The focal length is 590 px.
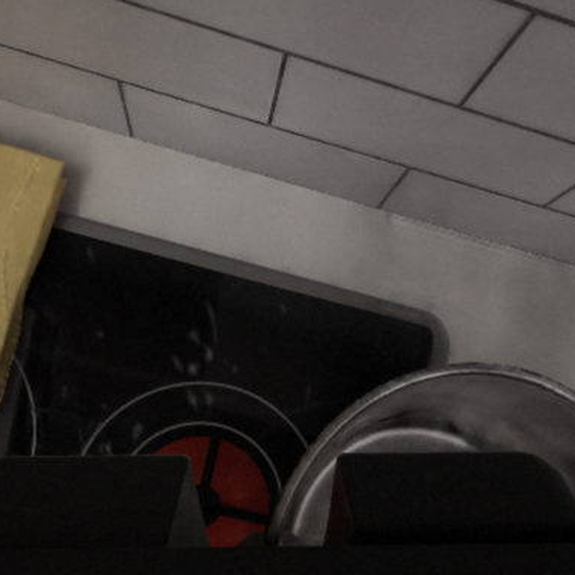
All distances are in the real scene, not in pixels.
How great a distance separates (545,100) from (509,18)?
1.18 inches

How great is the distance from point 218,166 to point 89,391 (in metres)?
0.099

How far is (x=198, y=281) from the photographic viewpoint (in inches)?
8.71

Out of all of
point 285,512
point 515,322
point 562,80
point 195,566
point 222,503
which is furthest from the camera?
point 515,322

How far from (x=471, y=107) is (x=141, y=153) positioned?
122 mm

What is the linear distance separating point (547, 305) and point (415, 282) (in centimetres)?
5.7

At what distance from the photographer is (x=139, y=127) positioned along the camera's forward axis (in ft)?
0.745

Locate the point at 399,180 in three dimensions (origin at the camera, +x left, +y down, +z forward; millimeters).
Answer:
(-40, -36, 220)

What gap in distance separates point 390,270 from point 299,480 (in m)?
0.121

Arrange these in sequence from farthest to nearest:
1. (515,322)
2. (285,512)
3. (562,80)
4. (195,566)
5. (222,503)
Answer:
(515,322)
(222,503)
(562,80)
(285,512)
(195,566)

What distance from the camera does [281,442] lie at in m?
0.211

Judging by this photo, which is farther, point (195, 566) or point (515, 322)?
point (515, 322)

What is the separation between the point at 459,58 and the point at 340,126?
0.156ft

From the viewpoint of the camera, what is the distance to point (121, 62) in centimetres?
19.2

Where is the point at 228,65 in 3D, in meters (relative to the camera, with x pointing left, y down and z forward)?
(0.017, -0.061, 0.181)

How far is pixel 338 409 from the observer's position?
0.218 m

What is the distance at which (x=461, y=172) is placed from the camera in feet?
0.676

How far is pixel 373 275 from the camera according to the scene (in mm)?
238

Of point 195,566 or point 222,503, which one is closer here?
point 195,566

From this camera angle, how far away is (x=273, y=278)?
0.226 metres

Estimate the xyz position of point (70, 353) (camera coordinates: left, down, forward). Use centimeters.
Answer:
(7.8, 2.5, 20.7)

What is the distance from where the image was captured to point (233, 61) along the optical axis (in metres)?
0.179

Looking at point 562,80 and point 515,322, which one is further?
point 515,322
